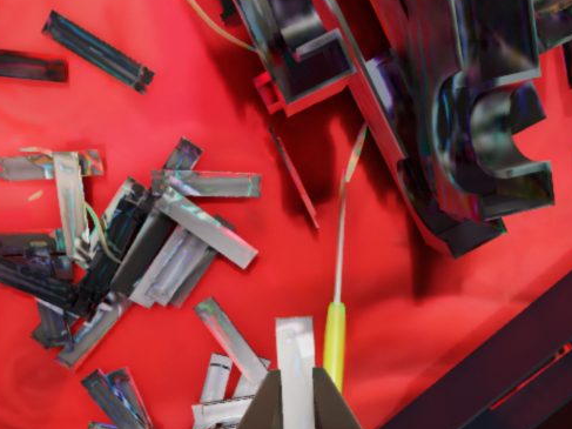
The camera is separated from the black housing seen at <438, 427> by 15 cm.
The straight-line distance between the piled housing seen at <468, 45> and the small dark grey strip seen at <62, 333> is 19 cm.
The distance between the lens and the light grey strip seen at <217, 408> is 17 cm.
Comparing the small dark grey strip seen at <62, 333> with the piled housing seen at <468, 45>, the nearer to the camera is the piled housing.
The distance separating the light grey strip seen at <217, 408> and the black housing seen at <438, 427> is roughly 9 cm.
